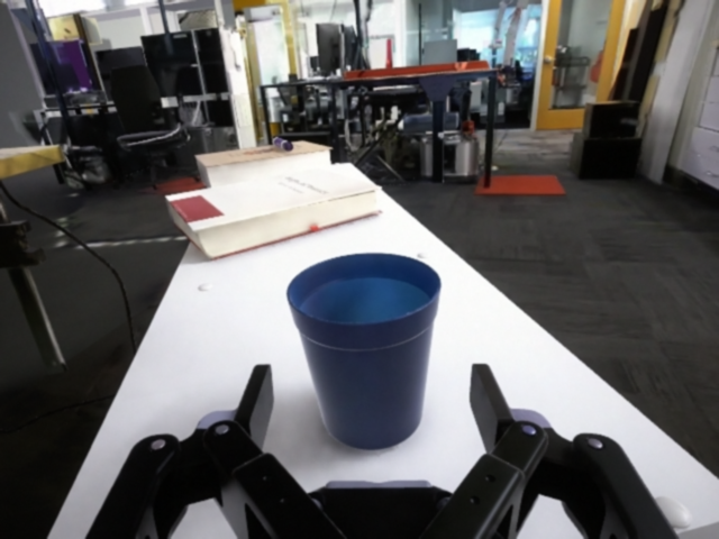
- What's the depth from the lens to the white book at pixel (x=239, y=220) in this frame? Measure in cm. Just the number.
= 46.7
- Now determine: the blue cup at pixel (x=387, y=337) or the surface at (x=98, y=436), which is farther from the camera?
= surface at (x=98, y=436)
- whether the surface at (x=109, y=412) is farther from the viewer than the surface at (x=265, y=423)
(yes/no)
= yes
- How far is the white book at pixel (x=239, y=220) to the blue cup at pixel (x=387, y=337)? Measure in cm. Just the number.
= 33.6
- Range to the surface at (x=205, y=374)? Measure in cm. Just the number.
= 28.2
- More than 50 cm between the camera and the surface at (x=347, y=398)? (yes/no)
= no
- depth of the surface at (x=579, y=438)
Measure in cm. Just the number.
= 13.2
